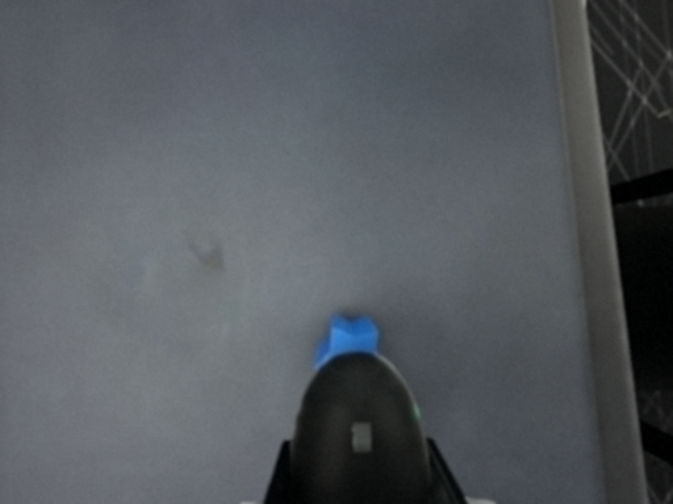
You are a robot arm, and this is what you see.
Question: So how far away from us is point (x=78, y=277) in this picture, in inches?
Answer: 7.6 in

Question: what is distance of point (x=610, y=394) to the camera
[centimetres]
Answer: 18.1 cm

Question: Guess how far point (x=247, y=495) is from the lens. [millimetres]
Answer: 183 mm

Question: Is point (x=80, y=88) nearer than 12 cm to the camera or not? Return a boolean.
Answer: false

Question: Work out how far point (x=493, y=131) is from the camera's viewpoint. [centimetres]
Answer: 20.1 cm

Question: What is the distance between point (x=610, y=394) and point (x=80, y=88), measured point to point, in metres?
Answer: 0.480 m

